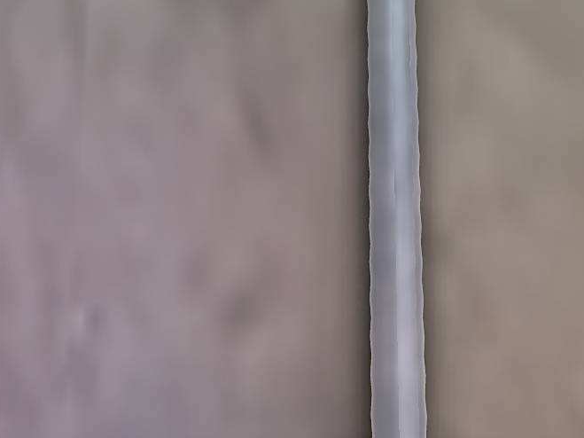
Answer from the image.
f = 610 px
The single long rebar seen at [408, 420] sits 9.2 centimeters from the camera.
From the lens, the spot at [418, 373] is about 9.4 centimeters away.
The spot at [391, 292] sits 9.6 centimeters from the camera.
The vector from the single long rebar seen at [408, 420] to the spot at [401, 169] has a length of 3.9 centimeters.
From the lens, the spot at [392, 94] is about 10.2 centimeters away.
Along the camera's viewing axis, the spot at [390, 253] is 9.7 centimeters out.
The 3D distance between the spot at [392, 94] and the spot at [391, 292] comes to 3.3 centimeters.
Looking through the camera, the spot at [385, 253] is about 9.8 centimeters away.
